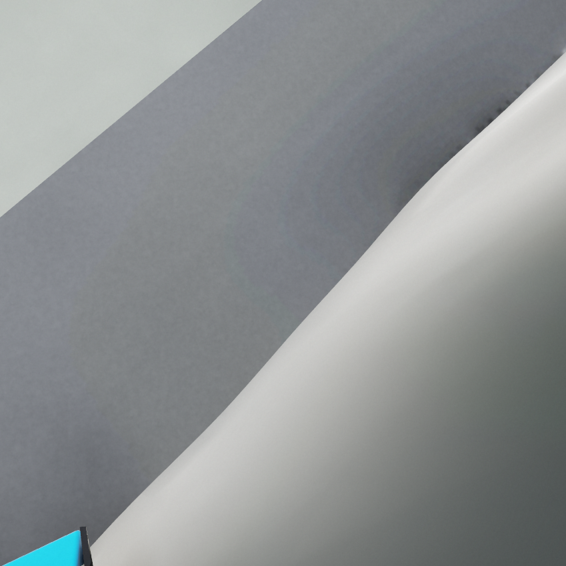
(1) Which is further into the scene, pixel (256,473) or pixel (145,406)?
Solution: pixel (145,406)
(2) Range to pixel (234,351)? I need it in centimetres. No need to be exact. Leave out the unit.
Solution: 24
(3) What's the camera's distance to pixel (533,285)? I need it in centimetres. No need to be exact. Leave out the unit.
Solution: 8
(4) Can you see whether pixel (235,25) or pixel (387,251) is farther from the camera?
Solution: pixel (235,25)
